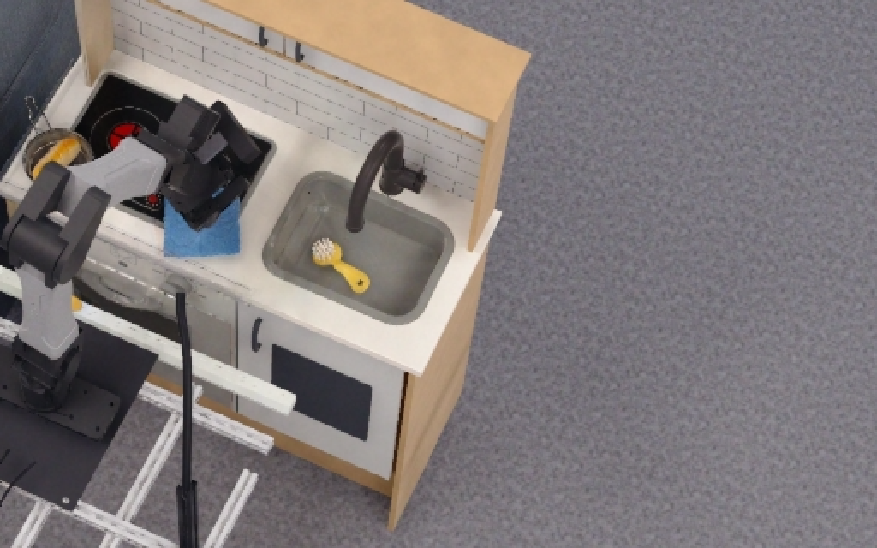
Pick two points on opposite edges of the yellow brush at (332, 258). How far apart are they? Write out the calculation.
Actual size ≈ 9.7 cm
Opposite edges: (313, 244), (368, 284)
Size in pixels = sqrt((368 - 313)^2 + (284 - 244)^2) = 68 px
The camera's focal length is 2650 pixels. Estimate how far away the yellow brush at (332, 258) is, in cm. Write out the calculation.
Distance = focal length * actual size / size in pixels = 2650 * 9.7 / 68 = 378.0 cm
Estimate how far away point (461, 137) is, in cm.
364.8
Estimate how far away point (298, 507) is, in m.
4.245
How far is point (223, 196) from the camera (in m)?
3.619
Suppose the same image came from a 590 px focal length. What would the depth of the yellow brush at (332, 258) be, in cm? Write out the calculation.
Distance = focal length * actual size / size in pixels = 590 * 9.7 / 68 = 84.2 cm
